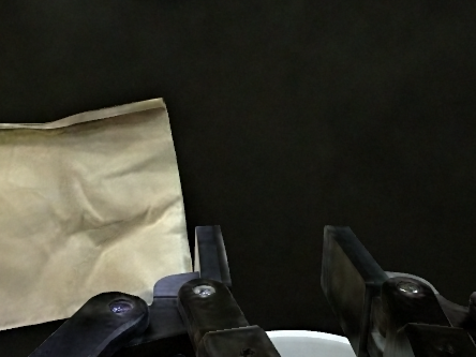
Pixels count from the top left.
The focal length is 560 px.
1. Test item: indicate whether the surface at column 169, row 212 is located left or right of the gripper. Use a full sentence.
From the hand's current position, the surface at column 169, row 212 is to the left.
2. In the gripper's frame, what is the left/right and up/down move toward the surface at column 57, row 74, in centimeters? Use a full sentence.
In its own frame, the gripper should go toward the surface at column 57, row 74 by 8.7 cm left and 3.8 cm up.
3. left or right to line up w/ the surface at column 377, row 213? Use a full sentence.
The surface at column 377, row 213 is positioned to the gripper's right.
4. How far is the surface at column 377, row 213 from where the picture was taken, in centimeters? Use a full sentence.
The distance between the camera and the surface at column 377, row 213 comes out to 26.8 cm.
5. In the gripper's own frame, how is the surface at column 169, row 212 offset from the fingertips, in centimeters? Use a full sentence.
In the end effector's own frame, reaching the surface at column 169, row 212 takes a move of 3.1 cm left, 2.2 cm down and 9.0 cm forward.
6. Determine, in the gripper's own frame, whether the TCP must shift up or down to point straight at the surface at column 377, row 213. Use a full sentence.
In the gripper's own frame, the vertical direction toward the surface at column 377, row 213 is down.
